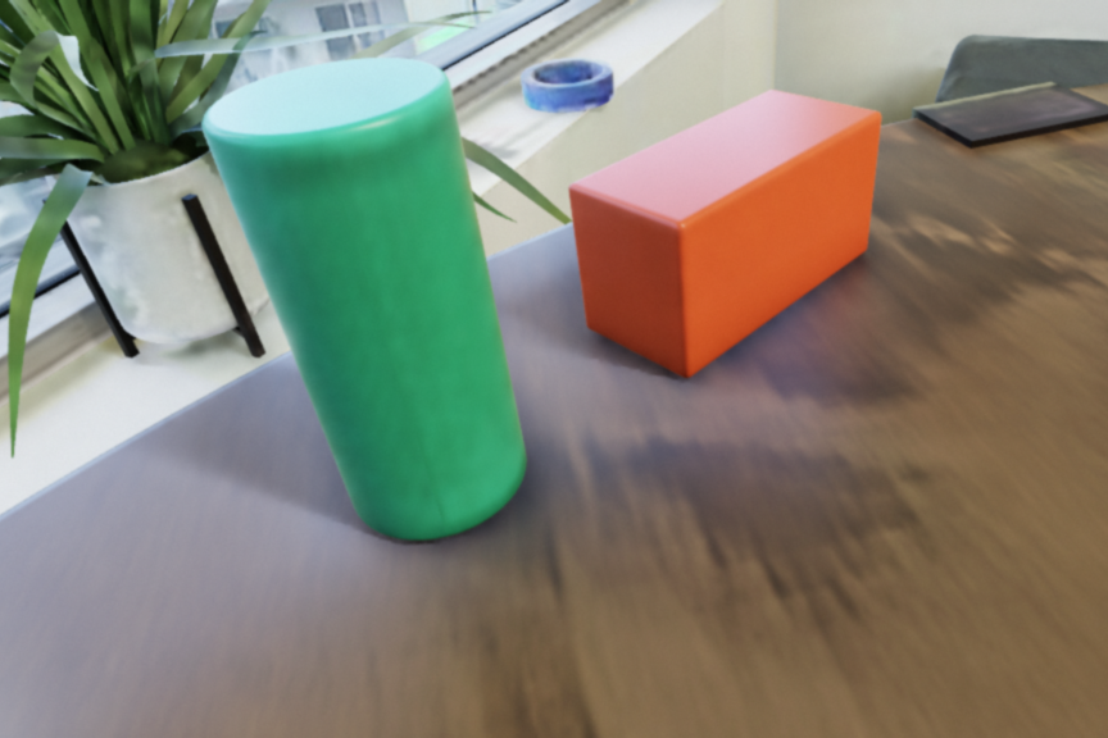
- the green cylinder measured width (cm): 2.7
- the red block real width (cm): 4.1
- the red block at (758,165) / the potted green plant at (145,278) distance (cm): 44.5
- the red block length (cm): 6.6
